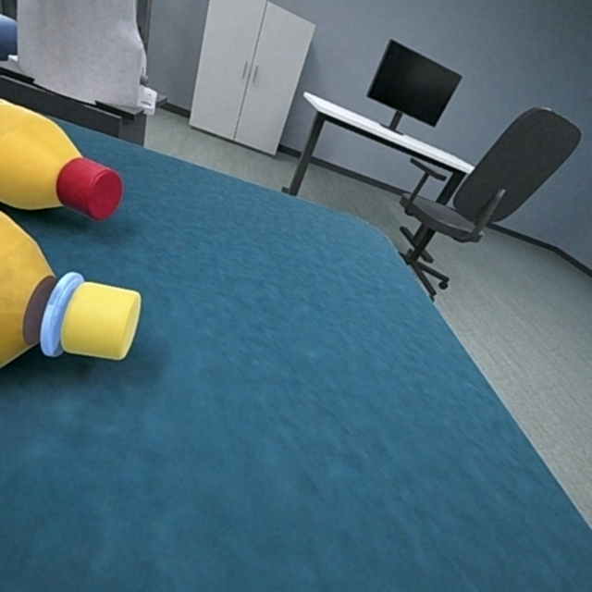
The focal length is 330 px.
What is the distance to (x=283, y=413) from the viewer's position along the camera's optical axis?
0.549ft

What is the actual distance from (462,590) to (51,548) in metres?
0.150

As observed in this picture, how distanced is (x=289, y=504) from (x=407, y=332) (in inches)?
6.95

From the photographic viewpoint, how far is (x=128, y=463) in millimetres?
125

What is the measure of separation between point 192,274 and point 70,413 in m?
0.118

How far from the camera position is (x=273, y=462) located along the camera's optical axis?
146 mm

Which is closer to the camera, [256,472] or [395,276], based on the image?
[256,472]

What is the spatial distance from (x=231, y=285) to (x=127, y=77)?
41.2cm

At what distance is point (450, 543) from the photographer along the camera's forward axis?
5.73 inches

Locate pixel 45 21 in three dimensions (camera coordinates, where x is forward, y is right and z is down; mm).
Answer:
(397, -300, -329)

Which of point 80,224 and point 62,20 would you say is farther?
point 62,20

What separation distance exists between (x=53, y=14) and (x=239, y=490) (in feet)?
1.818

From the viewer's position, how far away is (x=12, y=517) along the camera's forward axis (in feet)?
0.336

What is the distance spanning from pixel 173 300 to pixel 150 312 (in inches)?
0.70

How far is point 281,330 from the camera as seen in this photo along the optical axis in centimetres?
21.8

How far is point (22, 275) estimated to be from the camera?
0.389 ft

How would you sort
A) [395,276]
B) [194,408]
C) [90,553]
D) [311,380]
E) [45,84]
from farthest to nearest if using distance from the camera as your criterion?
[45,84] → [395,276] → [311,380] → [194,408] → [90,553]

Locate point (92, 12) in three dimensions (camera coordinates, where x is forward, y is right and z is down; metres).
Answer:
(0.398, -0.245, -0.341)

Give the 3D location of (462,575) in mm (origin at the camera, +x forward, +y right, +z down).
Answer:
(136, 68, 115)

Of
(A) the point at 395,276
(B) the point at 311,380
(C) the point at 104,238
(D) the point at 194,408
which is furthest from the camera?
(A) the point at 395,276

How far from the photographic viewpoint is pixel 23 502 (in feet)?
0.348

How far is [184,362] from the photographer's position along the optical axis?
0.171 m
